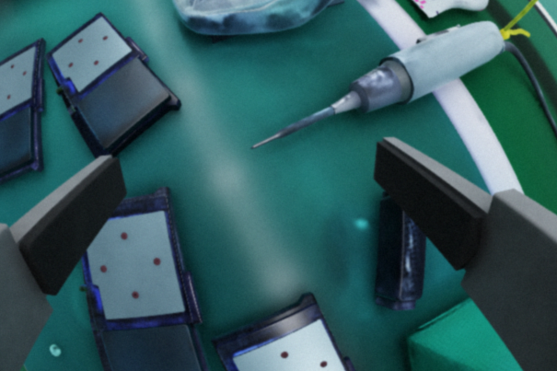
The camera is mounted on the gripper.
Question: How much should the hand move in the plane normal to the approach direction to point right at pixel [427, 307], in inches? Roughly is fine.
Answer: right: 5 inches, down: 4 inches

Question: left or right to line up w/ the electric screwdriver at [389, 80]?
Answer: right

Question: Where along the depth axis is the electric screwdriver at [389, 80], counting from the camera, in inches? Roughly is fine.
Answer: approximately 6 inches

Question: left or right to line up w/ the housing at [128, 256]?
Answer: left

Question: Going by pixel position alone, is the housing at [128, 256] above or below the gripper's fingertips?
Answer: below

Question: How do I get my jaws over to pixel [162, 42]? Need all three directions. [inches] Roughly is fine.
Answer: left: 2 inches, up: 2 inches, forward: 6 inches

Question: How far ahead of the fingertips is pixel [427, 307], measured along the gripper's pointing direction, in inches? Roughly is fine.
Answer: approximately 1 inch

